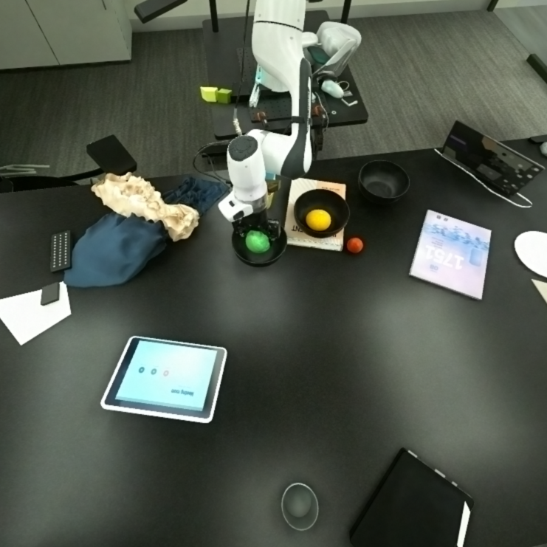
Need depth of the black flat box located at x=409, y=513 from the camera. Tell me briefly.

75 centimetres.

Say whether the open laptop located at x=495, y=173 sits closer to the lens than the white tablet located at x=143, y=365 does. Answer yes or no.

no

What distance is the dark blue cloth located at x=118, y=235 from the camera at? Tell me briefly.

Maybe 99 centimetres.

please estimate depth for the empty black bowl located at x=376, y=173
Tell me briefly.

The empty black bowl located at x=376, y=173 sits about 121 centimetres away.

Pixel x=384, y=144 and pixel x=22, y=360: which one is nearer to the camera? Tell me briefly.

Pixel x=22, y=360.

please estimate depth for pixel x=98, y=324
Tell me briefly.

Roughly 95 centimetres.

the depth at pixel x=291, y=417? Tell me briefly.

That's 85 centimetres.

